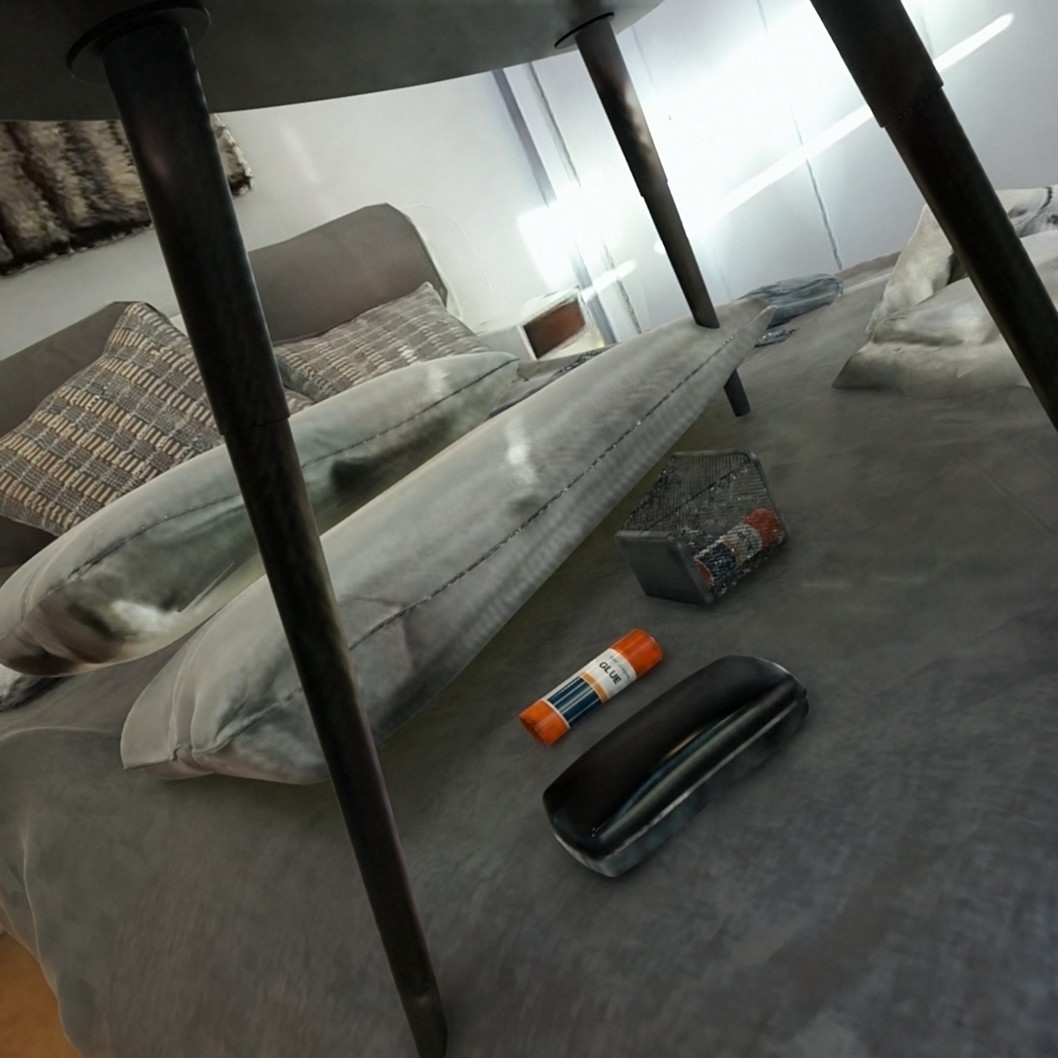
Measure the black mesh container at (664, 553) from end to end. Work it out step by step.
Physical size ≈ 13.3 cm
Opposite edges: (635, 576), (763, 470)
Apparent size = √((763 − 635)² + (576 − 470)²) = 166 px
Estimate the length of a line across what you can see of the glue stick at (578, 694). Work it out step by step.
Physical size ≈ 8.4 cm
Opposite edges: (529, 733), (625, 659)
Apparent size = √((625 − 529)² + (733 − 659)²) = 121 px
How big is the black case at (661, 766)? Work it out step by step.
Physical size ≈ 15.8 cm
Opposite edges: (565, 847), (781, 667)
Apparent size = √((781 − 565)² + (847 − 667)²) = 281 px
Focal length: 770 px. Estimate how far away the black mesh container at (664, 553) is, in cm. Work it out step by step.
Depth = focal length × physical size / apparent size = 770 × 13.3 / 166 = 61.7 cm
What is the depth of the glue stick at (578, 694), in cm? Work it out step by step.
Depth = focal length × physical size / apparent size = 770 × 8.4 / 121 = 53.5 cm
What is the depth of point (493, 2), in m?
0.49
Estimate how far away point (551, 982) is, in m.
0.37
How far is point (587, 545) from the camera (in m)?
0.80
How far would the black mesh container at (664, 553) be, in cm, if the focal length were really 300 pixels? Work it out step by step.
Depth = focal length × physical size / apparent size = 300 × 13.3 / 166 = 24.0 cm
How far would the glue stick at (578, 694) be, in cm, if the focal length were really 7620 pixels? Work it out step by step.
Depth = focal length × physical size / apparent size = 7620 × 8.4 / 121 = 529.0 cm
